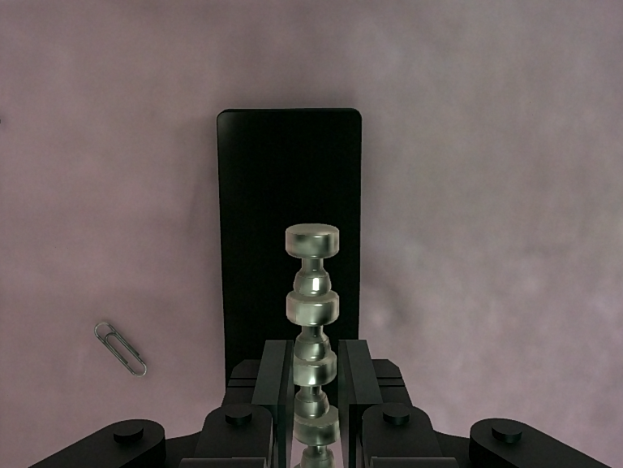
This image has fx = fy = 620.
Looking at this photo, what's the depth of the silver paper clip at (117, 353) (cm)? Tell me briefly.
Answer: 25.3 cm.
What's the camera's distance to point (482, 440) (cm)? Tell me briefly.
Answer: Approximately 10.4 cm.
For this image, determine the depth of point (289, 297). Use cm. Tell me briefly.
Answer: 15.0 cm or so.
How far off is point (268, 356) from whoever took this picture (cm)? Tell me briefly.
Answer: The depth is 14.2 cm.
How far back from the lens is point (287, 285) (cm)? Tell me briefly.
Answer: 20.9 cm.
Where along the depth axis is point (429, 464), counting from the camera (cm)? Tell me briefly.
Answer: Roughly 8.8 cm from the viewpoint.
